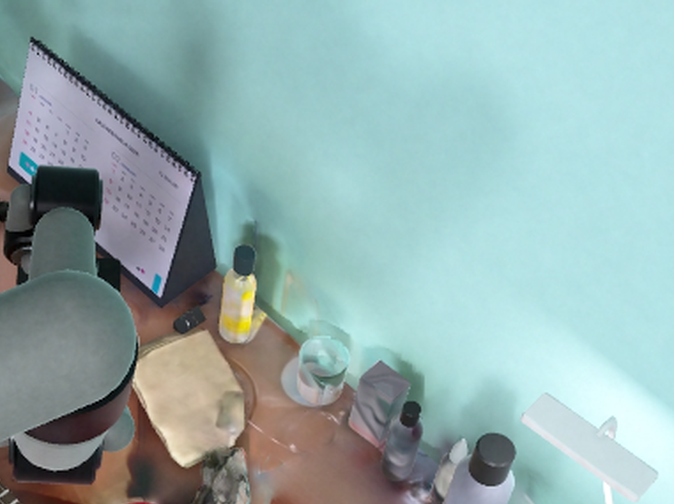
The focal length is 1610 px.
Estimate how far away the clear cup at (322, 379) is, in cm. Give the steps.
Real size ≈ 6.9 cm
Endpoints: (321, 404), (325, 336)
Size in pixels = √((325 - 321)² + (404 - 336)²) = 68 px
Distance = focal length · real size / size in pixels = 1610 · 6.9 / 68 = 163.4 cm
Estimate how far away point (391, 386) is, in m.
1.539
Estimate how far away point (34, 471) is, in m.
1.196
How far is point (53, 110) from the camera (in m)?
1.689
